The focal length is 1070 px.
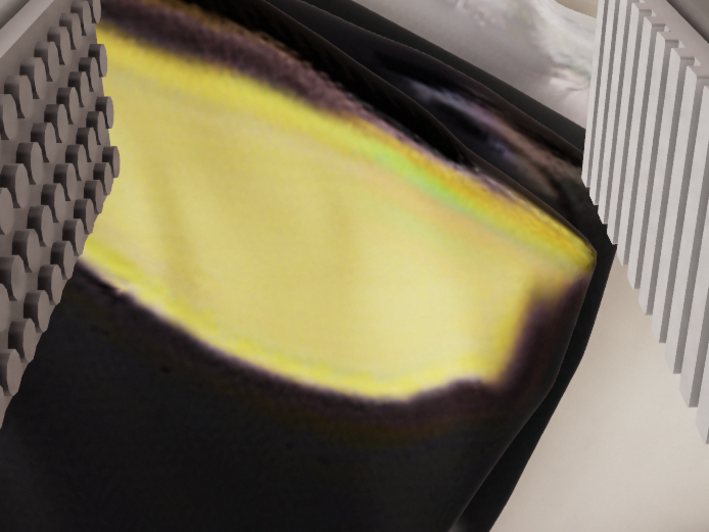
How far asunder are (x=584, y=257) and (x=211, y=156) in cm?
8.0

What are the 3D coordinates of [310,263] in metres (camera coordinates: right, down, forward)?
(-0.009, 0.000, 0.220)

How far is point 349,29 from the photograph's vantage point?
0.782 feet

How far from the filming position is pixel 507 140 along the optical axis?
0.236 m

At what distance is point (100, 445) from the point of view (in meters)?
0.222

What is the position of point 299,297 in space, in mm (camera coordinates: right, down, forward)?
(-11, 6, 221)

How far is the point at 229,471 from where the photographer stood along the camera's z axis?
225 millimetres

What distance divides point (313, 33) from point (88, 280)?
0.227 feet

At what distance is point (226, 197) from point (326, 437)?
2.15 inches

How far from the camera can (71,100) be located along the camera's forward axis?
90 millimetres

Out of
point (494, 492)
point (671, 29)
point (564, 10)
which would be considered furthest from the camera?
point (564, 10)

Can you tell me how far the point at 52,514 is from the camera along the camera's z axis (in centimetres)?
22.5

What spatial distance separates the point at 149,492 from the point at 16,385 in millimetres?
155

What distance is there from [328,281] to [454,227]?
0.028 meters

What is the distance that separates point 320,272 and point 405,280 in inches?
0.69

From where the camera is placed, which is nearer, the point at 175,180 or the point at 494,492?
the point at 175,180

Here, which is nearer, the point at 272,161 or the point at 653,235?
the point at 653,235

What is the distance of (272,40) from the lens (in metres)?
0.221

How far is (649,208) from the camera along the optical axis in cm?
8.5

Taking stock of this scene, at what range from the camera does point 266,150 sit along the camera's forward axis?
0.217 m

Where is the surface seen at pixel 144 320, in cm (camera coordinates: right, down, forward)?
(-4.2, 1.1, 21.8)

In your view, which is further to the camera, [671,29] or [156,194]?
[156,194]

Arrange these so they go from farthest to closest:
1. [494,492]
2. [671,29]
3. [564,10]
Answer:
[564,10] → [494,492] → [671,29]
